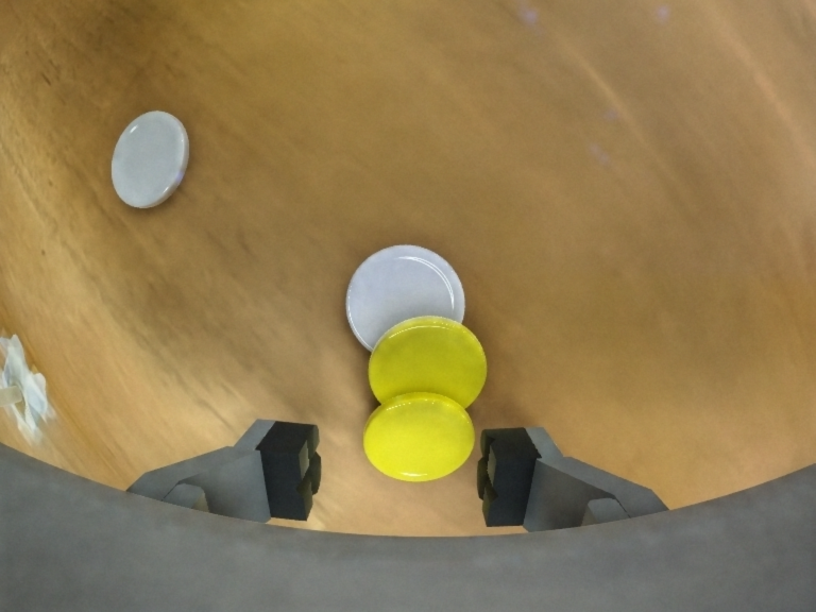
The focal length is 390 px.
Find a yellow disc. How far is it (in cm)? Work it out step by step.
Location: (442, 428)
Edges: (363, 436), (474, 436)
Size in the image = 474 - 363 = 111 px
Physical size: about 2.9 cm
Depth = focal length * physical size / size in the image = 390 * 2.9 / 111 = 10.2 cm
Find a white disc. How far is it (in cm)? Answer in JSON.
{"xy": [154, 135], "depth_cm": 9.1}
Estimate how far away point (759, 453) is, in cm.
10.6
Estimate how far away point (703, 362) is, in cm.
10.1
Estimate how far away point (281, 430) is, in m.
0.081
